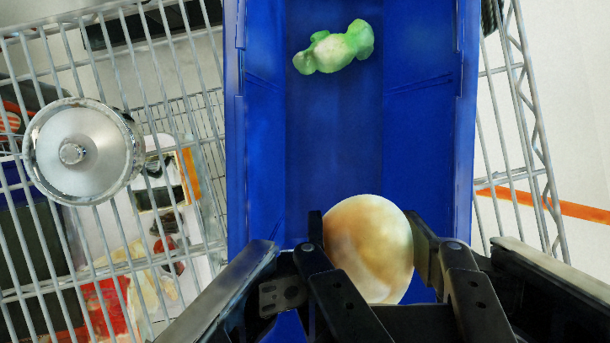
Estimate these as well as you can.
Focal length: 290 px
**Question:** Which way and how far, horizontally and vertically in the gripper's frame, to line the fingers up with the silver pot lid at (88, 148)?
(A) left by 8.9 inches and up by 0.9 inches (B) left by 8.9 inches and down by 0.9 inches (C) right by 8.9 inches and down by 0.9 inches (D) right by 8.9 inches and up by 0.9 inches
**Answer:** (A)

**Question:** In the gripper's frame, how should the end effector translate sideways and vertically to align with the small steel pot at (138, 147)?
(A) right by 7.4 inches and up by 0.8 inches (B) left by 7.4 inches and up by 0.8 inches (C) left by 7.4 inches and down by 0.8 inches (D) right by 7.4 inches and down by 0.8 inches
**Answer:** (B)

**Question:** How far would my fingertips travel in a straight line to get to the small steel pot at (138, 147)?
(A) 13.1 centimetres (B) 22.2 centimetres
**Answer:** (B)

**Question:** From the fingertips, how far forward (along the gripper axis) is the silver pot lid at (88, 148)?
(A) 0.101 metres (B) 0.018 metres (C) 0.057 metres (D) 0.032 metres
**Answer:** (A)

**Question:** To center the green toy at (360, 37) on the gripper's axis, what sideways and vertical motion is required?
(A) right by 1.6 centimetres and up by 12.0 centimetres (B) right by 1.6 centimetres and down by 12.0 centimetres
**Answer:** (A)

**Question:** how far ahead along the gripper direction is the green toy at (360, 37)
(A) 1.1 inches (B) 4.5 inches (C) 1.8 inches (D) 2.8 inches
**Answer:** (B)

